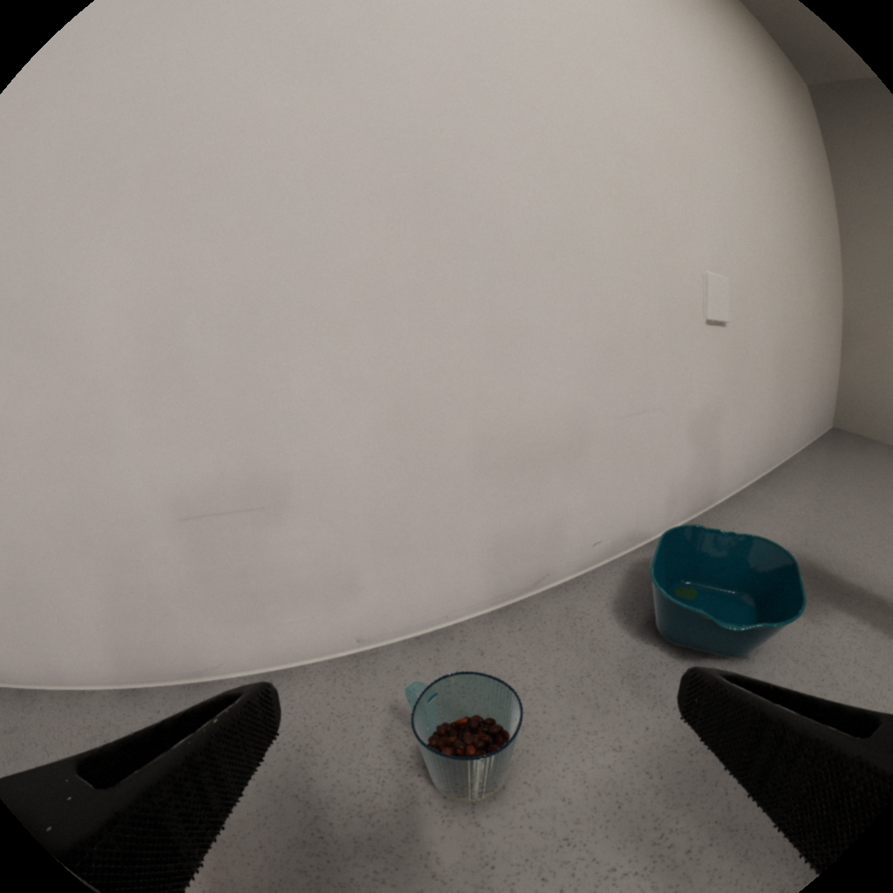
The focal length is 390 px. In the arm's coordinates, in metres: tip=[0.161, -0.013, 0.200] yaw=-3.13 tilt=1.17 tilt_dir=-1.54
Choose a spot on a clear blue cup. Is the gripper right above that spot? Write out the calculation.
Clear blue cup: at (477, 776)
Going straight down, the gripper lands at: (478, 887)
Offset right in the picture ≈ 0.003 m
Offset up in the picture ≈ 0.083 m
Picture right, in the arm's axes = (cos(yaw), sin(yaw)) = (cos(-3.13), sin(-3.13)) = (-1.000, -0.012)
Picture up, in the arm's axes = (-sin(yaw), cos(yaw)) = (0.012, -1.000)
Move = offset right × picture right + offset up × picture up = 0.003 × (-1.000, -0.012) + 0.083 × (0.012, -1.000) = (-0.002, -0.083) m
Goal = tip + move = (0.161, -0.013) + (-0.002, -0.083) = (0.159, -0.096) m
Length of the move = √((-0.002)² + (-0.083)²) = 0.083 m
Lined up (within 0.02 m)? 0.083 ≥ 0.02, so no
